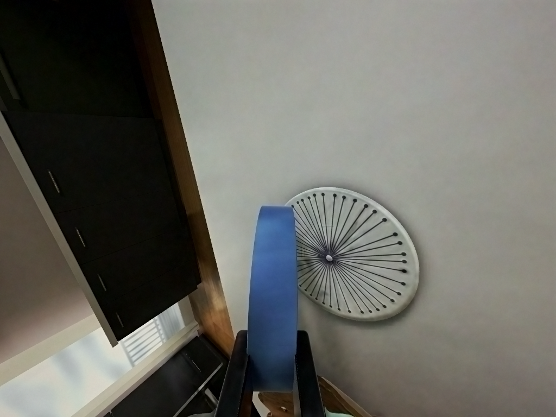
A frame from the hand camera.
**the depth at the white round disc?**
11.9 cm

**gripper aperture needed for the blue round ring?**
1.8 cm

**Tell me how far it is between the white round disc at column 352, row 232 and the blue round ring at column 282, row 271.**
6.7 cm

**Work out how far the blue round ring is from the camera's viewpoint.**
7.1 cm

